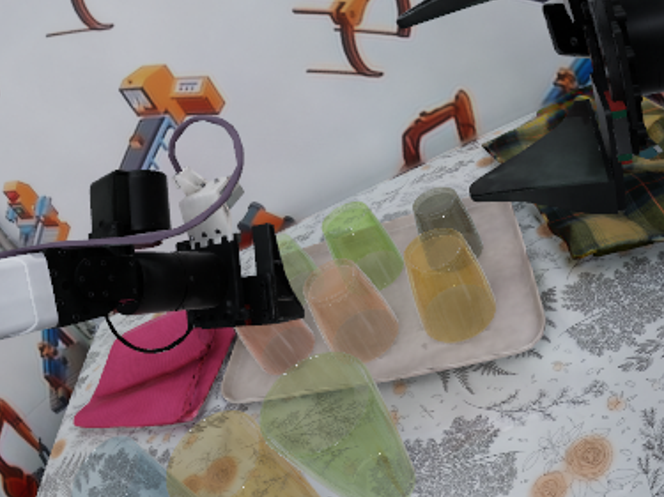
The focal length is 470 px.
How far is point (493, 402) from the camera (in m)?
0.38
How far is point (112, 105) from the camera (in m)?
0.70
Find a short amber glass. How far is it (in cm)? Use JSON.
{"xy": [452, 280], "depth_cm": 40.2}
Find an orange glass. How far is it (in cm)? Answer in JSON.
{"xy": [353, 305], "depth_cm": 45.2}
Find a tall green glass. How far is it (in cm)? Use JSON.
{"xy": [372, 474], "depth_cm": 29.9}
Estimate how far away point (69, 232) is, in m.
0.84
